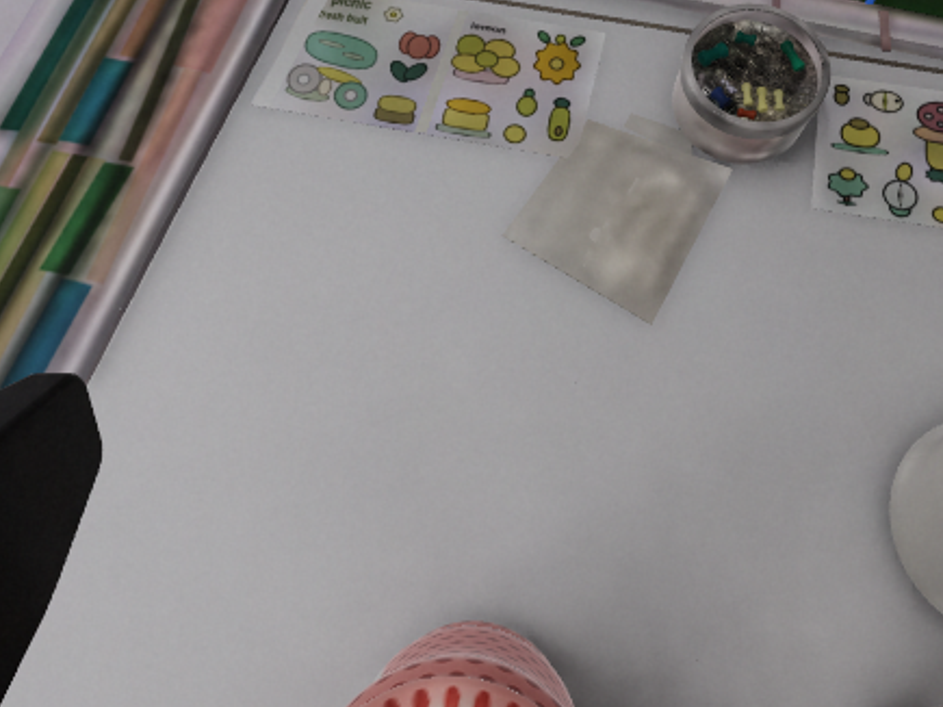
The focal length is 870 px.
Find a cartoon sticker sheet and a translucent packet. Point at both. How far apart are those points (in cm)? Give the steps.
Cartoon sticker sheet: at (870, 150), depth ≈ 38.4 cm
Translucent packet: at (618, 215), depth ≈ 36.8 cm
Difference in the image plane ≈ 11.6 cm
Depth difference = 38.4 - 36.8 = 1.6 cm
Distance = √(difference in the image plane² + depth difference²) = √(11.6² + 1.6²) = 11.7 cm
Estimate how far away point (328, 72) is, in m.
0.395
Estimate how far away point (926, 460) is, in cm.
31.5
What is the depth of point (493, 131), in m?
0.386
